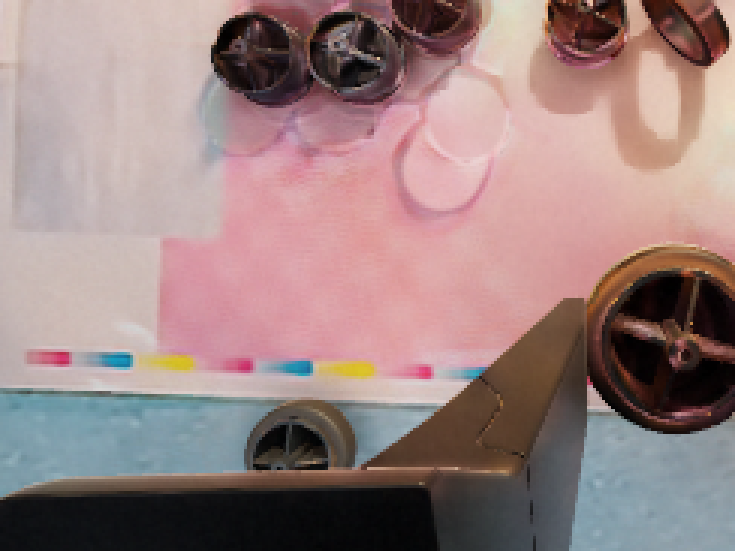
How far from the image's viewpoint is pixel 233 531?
0.137 ft

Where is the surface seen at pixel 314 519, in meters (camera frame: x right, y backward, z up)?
(-0.002, -0.040, -0.014)

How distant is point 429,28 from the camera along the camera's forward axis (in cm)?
19.6

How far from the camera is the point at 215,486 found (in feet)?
0.135

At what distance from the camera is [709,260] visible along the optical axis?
0.284 ft

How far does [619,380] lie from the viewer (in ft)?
0.305

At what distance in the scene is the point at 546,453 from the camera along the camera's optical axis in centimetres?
6.5

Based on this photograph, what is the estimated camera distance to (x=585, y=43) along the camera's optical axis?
0.179 metres

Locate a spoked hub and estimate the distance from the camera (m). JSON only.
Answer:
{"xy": [682, 374], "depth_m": 0.099}

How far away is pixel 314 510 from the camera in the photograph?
0.039 metres
